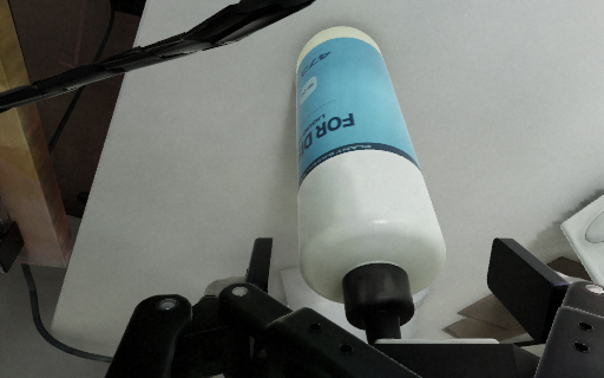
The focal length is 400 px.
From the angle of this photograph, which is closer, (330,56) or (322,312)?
(330,56)

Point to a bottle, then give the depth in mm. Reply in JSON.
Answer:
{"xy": [354, 105], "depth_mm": 199}

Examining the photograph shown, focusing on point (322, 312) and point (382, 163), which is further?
point (322, 312)

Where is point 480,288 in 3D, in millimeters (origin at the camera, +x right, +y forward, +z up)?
(228, 516, -127)

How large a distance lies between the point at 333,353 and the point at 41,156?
375mm

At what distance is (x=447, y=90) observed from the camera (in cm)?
31.0

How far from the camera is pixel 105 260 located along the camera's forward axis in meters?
0.458

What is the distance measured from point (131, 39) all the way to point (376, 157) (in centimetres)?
106.2

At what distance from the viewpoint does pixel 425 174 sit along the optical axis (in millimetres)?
372

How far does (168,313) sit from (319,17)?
0.226 m

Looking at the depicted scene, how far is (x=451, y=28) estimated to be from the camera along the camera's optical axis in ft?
0.904

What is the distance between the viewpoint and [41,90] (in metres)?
0.139

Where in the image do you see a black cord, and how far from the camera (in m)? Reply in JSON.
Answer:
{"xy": [71, 109], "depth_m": 0.698}

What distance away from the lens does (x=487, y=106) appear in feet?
1.053

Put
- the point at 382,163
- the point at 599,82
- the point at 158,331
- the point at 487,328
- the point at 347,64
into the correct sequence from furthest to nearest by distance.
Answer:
the point at 487,328
the point at 599,82
the point at 347,64
the point at 382,163
the point at 158,331

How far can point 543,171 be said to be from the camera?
1.222ft

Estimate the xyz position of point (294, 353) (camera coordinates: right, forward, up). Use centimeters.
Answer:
(-0.2, 8.6, -3.5)

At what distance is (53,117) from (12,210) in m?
0.972

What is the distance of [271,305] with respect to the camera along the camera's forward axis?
105 millimetres
